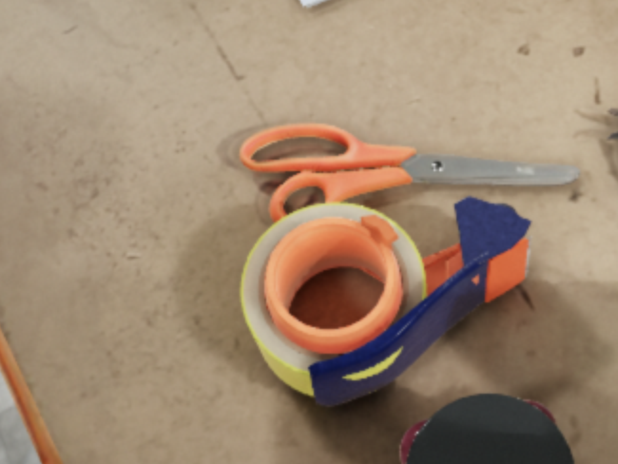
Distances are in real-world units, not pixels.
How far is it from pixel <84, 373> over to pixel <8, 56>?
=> 9.3 inches
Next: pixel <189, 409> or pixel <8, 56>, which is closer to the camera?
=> Pixel <189, 409>
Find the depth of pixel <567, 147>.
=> 28.6 inches
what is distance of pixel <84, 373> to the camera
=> 27.8 inches
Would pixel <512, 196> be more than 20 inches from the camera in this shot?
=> Yes
